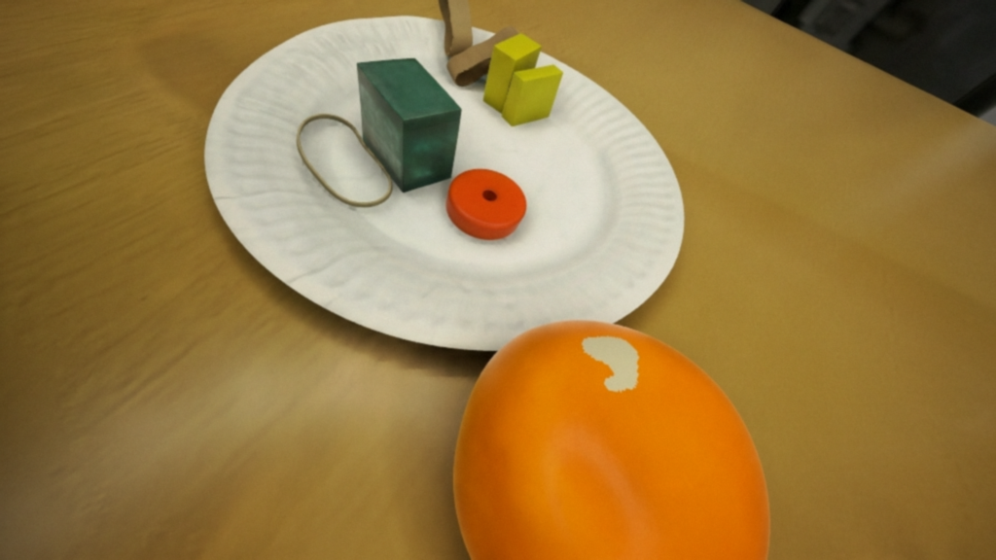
Need to know the nearer one: the small orange toy at pixel [468, 197] or the yellow block at pixel [526, 87].
the small orange toy
How wide is the small orange toy at pixel [468, 197] where the fingers would close on it? In inches, please.
approximately 1.4 in
distance from camera to the rubber band at pixel [303, 157]? In inches, please.
approximately 6.0 in
What's the depth of the dark green block at pixel [400, 88] in this frame? In inches, please.
approximately 5.5 in
Please give distance of the small orange toy at pixel [468, 197] from the dark green block at pixel [400, 88]. In inches, please.
approximately 2.0 in
